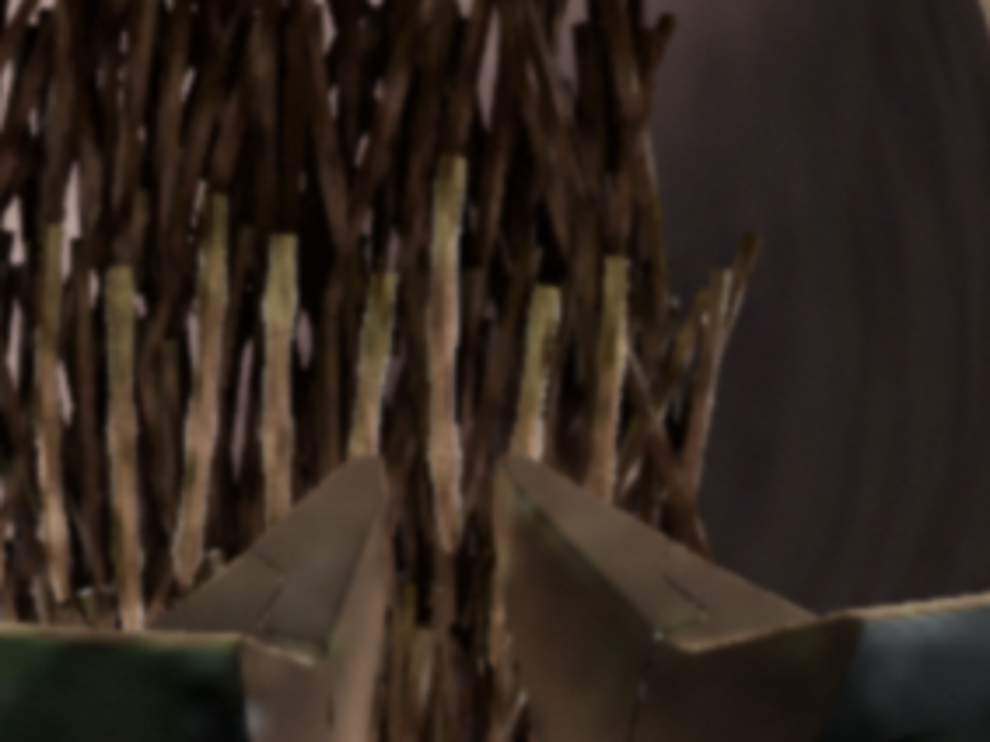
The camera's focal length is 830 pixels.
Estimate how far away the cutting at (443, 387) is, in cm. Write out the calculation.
True size: about 8.3 cm
Edges: (442, 542), (447, 154)
Size in the image = sqrt((447 - 442)^2 + (542 - 154)^2) = 388 px
Distance = focal length * true size / size in the image = 830 * 8.3 / 388 = 17.8 cm
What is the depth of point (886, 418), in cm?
20.4
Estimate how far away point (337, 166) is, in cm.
17.4
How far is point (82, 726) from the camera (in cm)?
3.6
